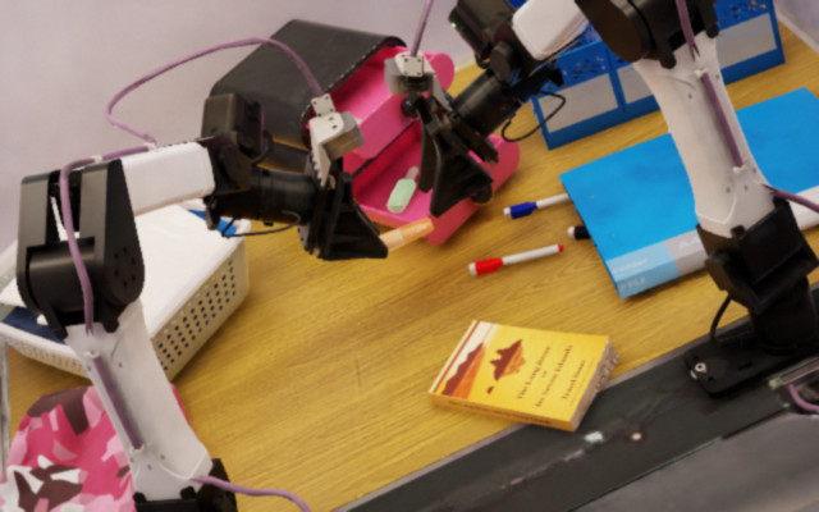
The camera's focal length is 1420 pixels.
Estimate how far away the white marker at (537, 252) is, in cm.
165.3
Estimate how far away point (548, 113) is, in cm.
176.8
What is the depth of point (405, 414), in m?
1.529
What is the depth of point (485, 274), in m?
1.660
